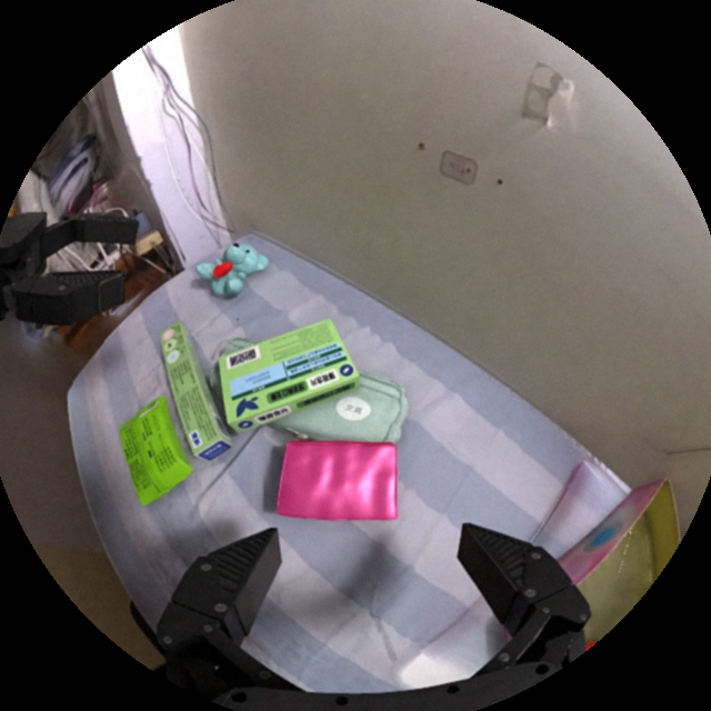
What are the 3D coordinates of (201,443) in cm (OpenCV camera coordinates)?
(-15.1, 8.6, 21.2)

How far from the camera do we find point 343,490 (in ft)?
0.60

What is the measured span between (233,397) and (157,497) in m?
0.16

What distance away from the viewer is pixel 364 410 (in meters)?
0.23

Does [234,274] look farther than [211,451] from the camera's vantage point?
Yes

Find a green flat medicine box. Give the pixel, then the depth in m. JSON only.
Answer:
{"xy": [283, 368], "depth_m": 0.228}

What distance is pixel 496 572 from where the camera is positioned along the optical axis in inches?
2.96

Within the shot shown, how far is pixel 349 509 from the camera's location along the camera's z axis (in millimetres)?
177

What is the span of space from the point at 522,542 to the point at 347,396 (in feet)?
0.62

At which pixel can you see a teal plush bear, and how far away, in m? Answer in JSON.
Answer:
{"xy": [242, 266], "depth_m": 0.351}

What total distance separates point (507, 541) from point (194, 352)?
37.6 centimetres

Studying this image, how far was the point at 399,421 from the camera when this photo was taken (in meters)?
0.23

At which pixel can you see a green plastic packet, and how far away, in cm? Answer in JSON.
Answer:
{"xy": [146, 461], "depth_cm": 19.7}

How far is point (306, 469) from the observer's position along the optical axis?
191 millimetres

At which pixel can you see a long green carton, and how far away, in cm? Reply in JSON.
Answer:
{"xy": [194, 392], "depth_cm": 24.2}

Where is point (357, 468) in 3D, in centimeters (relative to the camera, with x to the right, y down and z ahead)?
(0.1, 9.0, 19.4)

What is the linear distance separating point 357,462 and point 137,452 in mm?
246

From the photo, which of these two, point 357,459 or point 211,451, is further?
point 211,451

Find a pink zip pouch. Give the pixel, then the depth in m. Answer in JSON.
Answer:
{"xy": [344, 486], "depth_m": 0.185}

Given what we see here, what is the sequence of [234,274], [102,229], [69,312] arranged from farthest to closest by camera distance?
1. [234,274]
2. [102,229]
3. [69,312]

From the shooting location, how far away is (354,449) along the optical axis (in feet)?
0.67

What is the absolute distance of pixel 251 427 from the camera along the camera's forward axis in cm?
21.7
